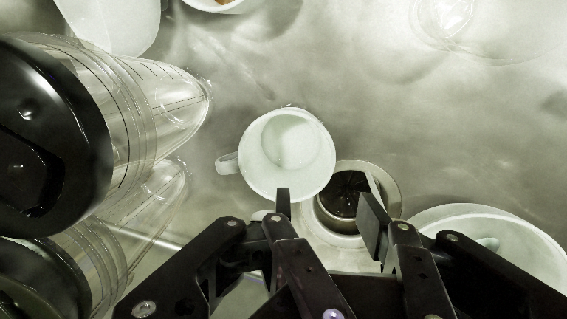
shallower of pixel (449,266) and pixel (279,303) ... pixel (279,303)
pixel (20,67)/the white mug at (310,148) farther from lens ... the white mug at (310,148)
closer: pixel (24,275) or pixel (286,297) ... pixel (286,297)
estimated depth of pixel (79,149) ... 12 cm
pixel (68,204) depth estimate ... 13 cm
